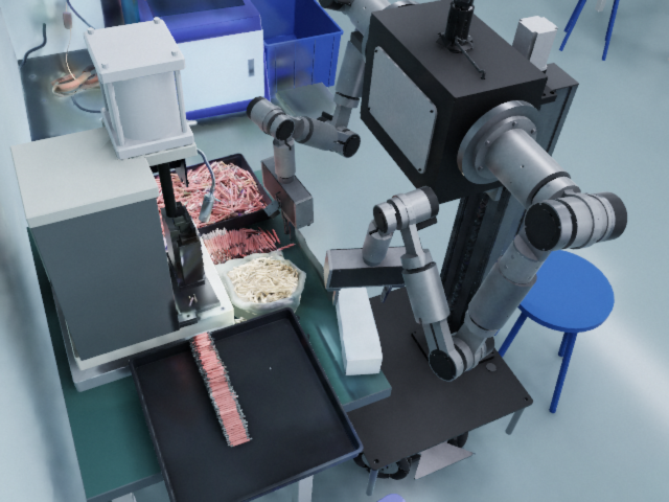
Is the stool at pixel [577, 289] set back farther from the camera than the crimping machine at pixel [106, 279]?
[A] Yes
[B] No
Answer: A
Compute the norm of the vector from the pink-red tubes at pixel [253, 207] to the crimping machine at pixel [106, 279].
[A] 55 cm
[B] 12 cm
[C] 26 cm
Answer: A
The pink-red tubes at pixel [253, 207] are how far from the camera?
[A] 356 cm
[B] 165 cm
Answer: B
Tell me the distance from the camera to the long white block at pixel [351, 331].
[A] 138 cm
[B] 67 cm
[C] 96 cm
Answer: A
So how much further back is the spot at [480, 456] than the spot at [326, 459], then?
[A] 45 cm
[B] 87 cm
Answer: B
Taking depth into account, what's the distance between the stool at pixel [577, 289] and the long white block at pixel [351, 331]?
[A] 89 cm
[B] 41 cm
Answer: A
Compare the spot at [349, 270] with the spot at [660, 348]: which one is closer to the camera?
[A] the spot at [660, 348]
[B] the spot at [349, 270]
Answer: B
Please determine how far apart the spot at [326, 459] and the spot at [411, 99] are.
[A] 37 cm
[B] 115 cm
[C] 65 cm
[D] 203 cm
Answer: C
